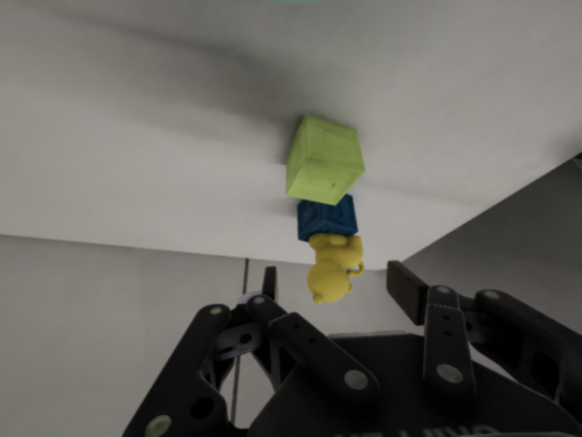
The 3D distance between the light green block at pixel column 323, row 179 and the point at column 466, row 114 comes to 14.5 centimeters.
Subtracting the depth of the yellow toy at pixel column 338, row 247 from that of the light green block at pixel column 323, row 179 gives -7.1 centimeters.
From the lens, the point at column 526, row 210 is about 84.4 centimeters away.
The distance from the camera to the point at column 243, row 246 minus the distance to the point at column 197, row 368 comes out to 37.6 centimeters.
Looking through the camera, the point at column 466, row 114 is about 22.6 centimeters away.
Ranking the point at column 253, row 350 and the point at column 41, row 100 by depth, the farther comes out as the point at column 41, row 100.
